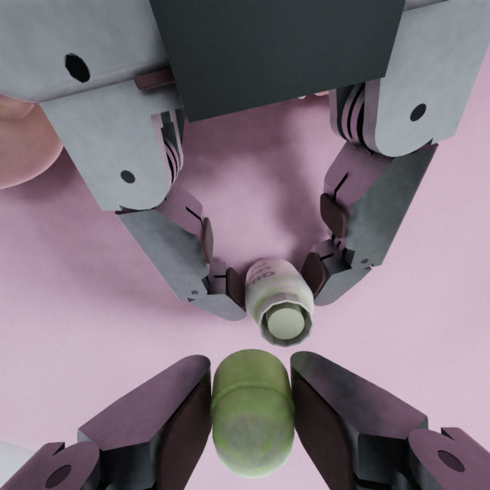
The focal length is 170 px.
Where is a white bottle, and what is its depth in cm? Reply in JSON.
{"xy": [286, 311], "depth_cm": 11.0}
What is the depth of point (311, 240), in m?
0.174
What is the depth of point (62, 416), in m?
0.253
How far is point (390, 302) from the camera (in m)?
0.192
